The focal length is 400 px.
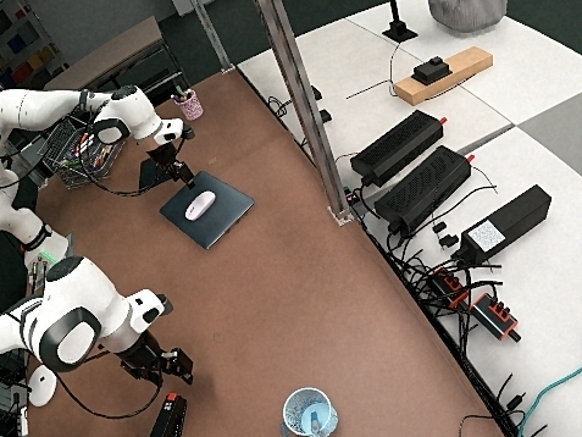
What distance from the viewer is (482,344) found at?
0.755 meters

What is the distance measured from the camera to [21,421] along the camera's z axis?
1155 millimetres

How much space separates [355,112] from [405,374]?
36.33 inches

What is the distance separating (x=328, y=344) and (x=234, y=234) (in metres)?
0.455

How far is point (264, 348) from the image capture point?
0.902 meters

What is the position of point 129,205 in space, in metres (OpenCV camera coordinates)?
(-0.608, -0.057, 1.428)

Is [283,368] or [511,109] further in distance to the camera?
[511,109]

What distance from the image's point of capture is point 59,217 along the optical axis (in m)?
1.570

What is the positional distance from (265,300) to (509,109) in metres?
1.003

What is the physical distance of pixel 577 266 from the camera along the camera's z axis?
0.781m

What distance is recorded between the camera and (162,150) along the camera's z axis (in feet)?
3.392

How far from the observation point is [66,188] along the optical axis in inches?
67.22

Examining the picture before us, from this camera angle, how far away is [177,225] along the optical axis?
4.078 feet

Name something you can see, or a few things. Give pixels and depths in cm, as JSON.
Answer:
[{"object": "light blue mesh cup", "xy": [305, 422], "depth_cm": 75.8}, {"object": "charger", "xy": [417, 191], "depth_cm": 99.2}, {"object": "stapler", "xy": [168, 429], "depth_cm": 77.7}, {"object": "long black box", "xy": [487, 230], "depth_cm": 82.9}]

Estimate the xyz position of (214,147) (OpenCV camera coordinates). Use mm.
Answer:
(-290, -273, 1480)

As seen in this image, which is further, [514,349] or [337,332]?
[337,332]

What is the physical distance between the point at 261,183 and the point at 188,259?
0.331m
